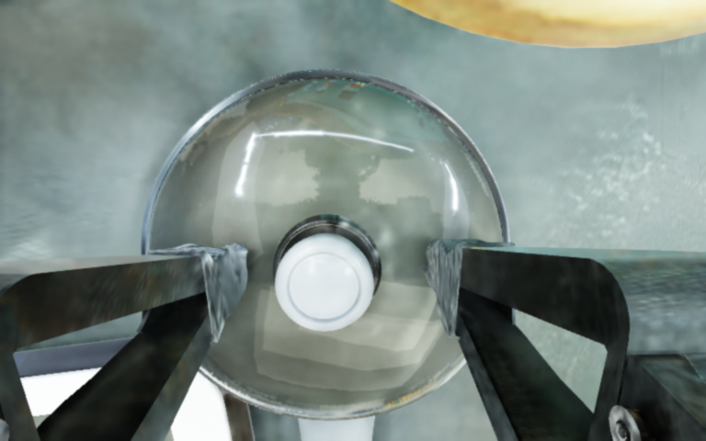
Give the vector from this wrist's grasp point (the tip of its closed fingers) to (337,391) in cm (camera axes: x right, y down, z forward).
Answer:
(0.0, 4.6, 1.1)

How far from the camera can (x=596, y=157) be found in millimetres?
166

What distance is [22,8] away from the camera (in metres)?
0.15

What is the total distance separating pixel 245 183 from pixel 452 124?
0.213 feet

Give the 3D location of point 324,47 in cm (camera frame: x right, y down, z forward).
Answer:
(-1.1, -6.7, 15.7)

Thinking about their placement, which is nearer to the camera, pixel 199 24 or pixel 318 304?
pixel 318 304

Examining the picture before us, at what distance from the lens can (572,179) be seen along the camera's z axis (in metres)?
0.17

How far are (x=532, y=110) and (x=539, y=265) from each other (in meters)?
0.12

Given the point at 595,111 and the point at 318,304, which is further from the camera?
the point at 595,111

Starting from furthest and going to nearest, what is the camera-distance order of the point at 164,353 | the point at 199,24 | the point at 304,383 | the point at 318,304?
the point at 199,24 → the point at 304,383 → the point at 318,304 → the point at 164,353

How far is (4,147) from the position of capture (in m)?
0.16

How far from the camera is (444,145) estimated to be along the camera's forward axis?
0.394 feet

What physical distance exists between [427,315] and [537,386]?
0.05 m

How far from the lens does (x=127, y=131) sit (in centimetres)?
16.1

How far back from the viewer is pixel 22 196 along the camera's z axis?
0.541ft

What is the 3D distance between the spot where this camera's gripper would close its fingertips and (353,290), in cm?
1.6

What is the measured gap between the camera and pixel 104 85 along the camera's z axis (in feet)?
0.52

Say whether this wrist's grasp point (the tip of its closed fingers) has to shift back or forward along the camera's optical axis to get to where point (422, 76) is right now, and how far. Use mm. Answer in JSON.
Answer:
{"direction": "forward", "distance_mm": 37}

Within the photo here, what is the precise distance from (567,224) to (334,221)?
0.360 ft

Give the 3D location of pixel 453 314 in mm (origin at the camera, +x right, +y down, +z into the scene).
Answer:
(24, 22, 97)

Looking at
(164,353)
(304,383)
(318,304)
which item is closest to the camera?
(164,353)

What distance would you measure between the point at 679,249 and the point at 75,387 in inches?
9.62

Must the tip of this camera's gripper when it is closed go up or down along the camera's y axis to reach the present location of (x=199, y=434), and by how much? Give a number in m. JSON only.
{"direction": "down", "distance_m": 0.067}

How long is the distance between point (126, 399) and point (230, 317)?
5.0cm

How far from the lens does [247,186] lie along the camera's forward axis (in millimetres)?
119

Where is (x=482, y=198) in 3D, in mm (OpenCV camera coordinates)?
(39, -7, 123)

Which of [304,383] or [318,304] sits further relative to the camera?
[304,383]
